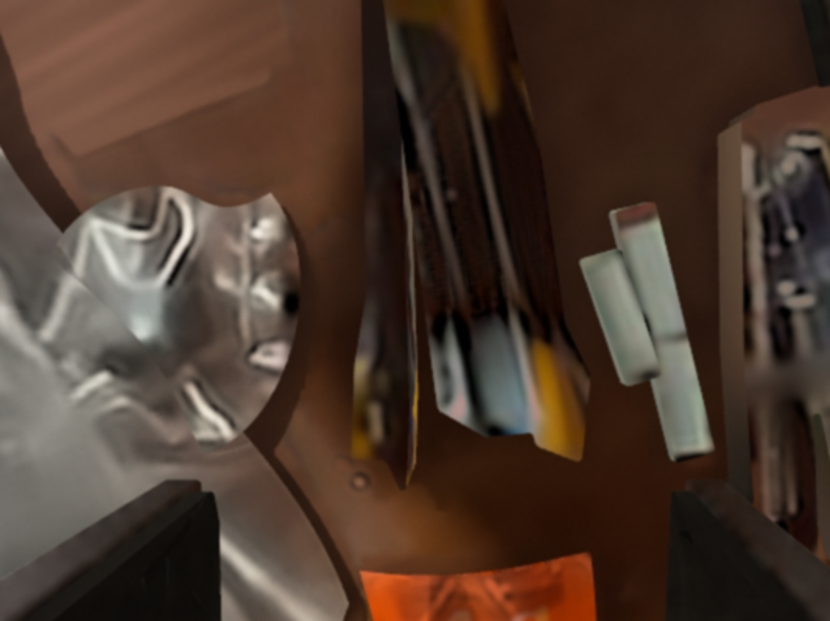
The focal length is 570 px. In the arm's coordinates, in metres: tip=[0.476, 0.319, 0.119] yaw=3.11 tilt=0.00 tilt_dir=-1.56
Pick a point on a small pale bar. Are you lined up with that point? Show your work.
Small pale bar: pixel (670, 336)
Spot straight below the gripper: (465, 430)
Gap right in the image ~ 0.044 m
Gap up in the image ~ 0.021 m
Image right, in the arm's axes = (cos(yaw), sin(yaw)) = (cos(3.11), sin(3.11)) = (-1.000, 0.032)
Image up, in the arm's axes = (-sin(yaw), cos(yaw)) = (-0.032, -1.000)
Move = gap right * image right + gap up * image up = 0.044 * (-1.000, 0.032) + 0.021 * (-0.032, -1.000) = (-0.045, -0.020) m
New position = tip + move = (0.476, 0.319) + (-0.045, -0.020) = (0.431, 0.299) m
Length of the move = sqrt((-0.045)**2 + (-0.020)**2) = 0.049 m
Lined up (within 0.02 m)? 0.049 >= 0.02, so no
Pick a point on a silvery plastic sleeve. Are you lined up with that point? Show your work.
Silvery plastic sleeve: pixel (226, 305)
Spot straight below the gripper: (465, 430)
Gap right in the image ~ -0.049 m
Gap up in the image ~ 0.028 m
Image right, in the arm's axes = (cos(yaw), sin(yaw)) = (cos(3.11), sin(3.11)) = (-1.000, 0.032)
Image up, in the arm's axes = (-sin(yaw), cos(yaw)) = (-0.032, -1.000)
Move = gap right * image right + gap up * image up = -0.049 * (-1.000, 0.032) + 0.028 * (-0.032, -1.000) = (0.048, -0.030) m
New position = tip + move = (0.476, 0.319) + (0.048, -0.030) = (0.524, 0.289) m
Length of the move = sqrt(0.048**2 + (-0.030)**2) = 0.057 m
Lined up (within 0.02 m)? 0.057 >= 0.02, so no
